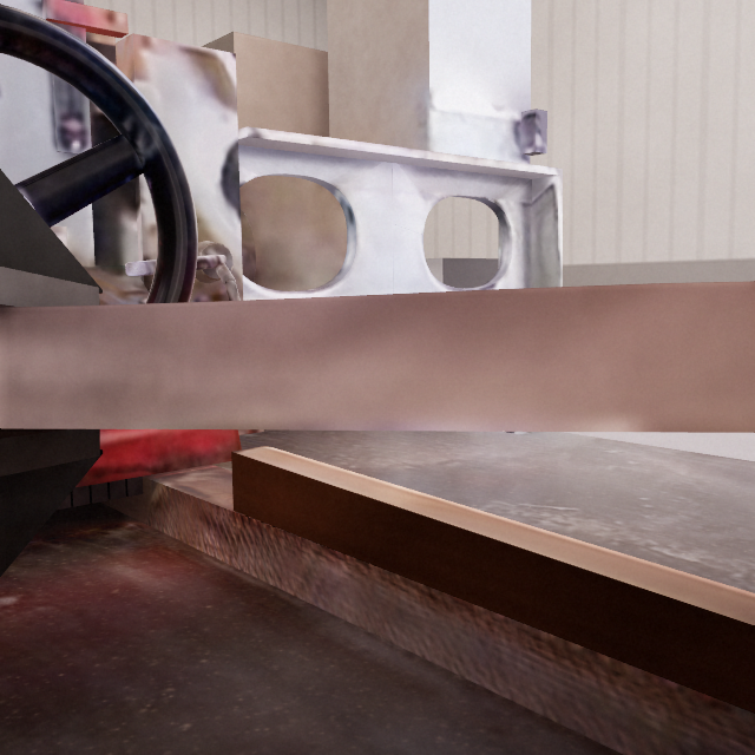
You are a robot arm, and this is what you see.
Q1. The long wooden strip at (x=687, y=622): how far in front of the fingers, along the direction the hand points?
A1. Around 11.4 centimeters

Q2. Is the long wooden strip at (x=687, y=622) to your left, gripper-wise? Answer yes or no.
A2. No

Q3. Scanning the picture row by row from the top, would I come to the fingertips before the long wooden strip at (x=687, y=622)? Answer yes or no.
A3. Yes

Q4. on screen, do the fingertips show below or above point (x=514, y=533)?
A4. Above

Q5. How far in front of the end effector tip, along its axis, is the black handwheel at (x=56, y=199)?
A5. Around 27.5 centimeters

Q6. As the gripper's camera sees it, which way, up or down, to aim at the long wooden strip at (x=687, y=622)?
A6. Down

